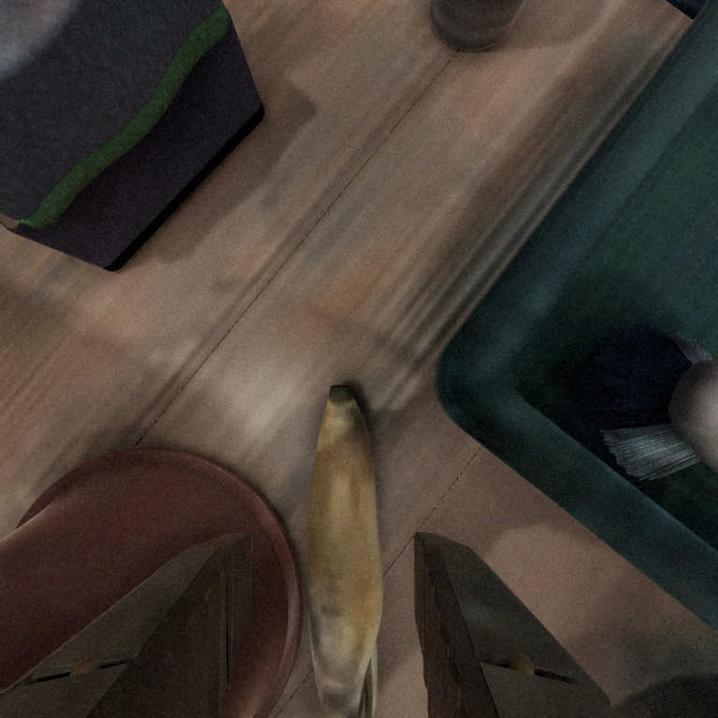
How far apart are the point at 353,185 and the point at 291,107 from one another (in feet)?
0.197

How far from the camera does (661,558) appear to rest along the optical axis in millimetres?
65

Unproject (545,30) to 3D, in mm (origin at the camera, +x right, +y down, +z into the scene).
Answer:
(110, -195, 148)

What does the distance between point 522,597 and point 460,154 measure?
0.246m

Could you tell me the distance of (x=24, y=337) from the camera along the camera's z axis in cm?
13.9

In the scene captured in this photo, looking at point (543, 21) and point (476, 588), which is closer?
point (476, 588)

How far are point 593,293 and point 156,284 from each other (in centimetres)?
24.2

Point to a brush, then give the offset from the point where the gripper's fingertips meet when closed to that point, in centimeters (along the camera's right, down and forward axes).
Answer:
(657,398), offset (13.4, -4.6, 3.1)

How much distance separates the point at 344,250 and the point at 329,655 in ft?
0.619

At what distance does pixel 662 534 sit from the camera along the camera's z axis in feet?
0.215

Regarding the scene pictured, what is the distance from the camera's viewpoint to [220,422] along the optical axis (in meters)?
0.137

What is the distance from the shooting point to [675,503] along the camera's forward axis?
0.131 metres

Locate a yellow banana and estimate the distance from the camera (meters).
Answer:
(337, 631), 0.102 meters

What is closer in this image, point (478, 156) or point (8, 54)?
point (8, 54)

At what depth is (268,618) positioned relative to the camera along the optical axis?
0.384ft

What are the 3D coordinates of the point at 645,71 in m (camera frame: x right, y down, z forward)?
(0.168, -0.169, 0.147)

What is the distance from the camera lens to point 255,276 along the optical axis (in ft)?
0.462

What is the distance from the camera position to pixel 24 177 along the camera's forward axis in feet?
0.278

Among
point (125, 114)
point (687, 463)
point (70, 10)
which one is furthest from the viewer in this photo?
point (687, 463)
